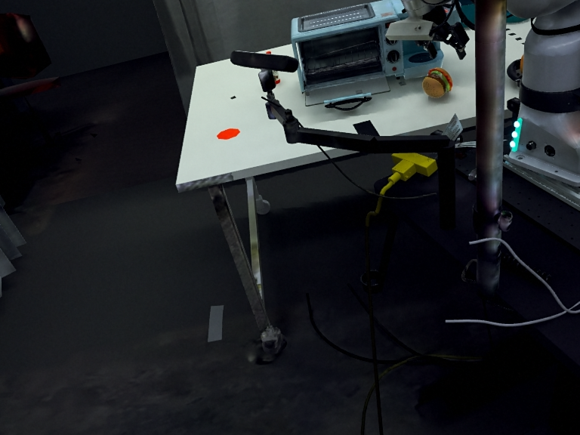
[request] Would you say the spot at pixel [338, 113] is behind the spot at pixel [365, 143], depth-wise, from the camera's view? Answer yes or no.
[reply] Yes
[request] Tell me which of the toy burger seen at [438, 81] and the spot at pixel [239, 48] is more distant from the lens.
[reply] The spot at pixel [239, 48]
[request] Is the spot at pixel [274, 49] in excess of 3 m from the lens? Answer yes or no.
[reply] No
